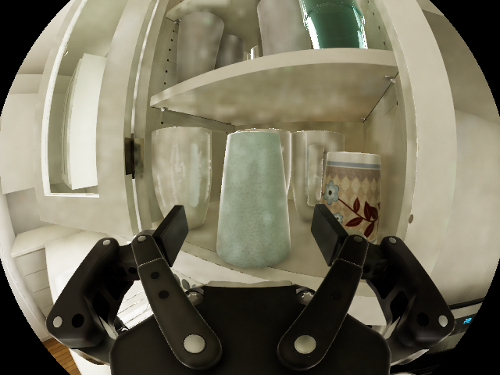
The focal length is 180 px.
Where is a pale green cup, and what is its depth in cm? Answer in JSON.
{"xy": [265, 203], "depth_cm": 16.2}
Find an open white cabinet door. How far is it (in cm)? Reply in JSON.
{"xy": [90, 167], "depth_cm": 20.0}
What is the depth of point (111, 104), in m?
0.176
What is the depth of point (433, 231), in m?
0.077
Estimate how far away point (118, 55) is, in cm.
16.2
